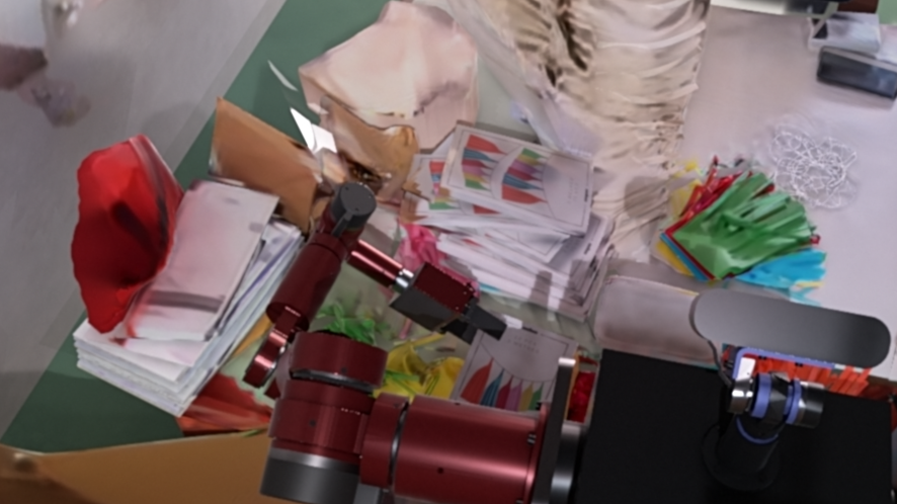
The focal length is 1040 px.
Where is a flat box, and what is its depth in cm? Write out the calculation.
Pixel: (471, 167)
Opposite edges: (446, 160), (591, 200)
Apparent size = sqrt((591 - 446)^2 + (200 - 160)^2) = 150 px
True size: about 25.3 cm
Depth = focal length * true size / apparent size = 1040 * 25.3 / 150 = 175.4 cm
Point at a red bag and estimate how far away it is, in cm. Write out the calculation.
Pixel: (101, 252)
Opposite edges: (73, 230), (174, 238)
Apparent size = sqrt((174 - 73)^2 + (238 - 230)^2) = 101 px
True size: about 14.6 cm
Depth = focal length * true size / apparent size = 1040 * 14.6 / 101 = 150.3 cm
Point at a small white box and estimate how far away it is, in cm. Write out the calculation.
Pixel: (843, 36)
Opposite edges: (820, 28), (879, 33)
Apparent size = sqrt((879 - 820)^2 + (33 - 28)^2) = 59 px
True size: about 12.2 cm
Depth = focal length * true size / apparent size = 1040 * 12.2 / 59 = 215.1 cm
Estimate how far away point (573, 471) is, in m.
1.005
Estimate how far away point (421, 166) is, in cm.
175.6
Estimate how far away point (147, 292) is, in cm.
158.4
